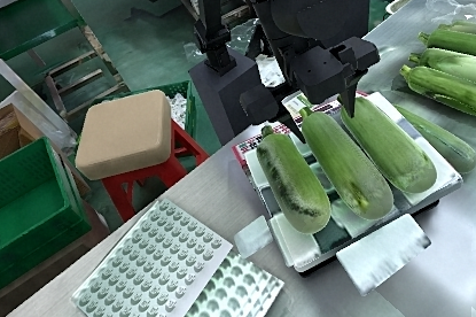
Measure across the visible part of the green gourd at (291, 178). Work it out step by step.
True size ≈ 6.5 cm
Opposite edges: (272, 189), (310, 168)
Size in the image = √((310 - 272)² + (189 - 168)²) = 43 px
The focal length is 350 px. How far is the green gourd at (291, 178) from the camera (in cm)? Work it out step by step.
Distance = focal length × true size / size in the image = 350 × 6.5 / 43 = 52.9 cm
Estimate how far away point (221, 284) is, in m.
0.571
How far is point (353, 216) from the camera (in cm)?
50.8
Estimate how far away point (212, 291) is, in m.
0.566
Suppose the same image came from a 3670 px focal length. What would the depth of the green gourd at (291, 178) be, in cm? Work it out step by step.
Distance = focal length × true size / size in the image = 3670 × 6.5 / 43 = 554.8 cm
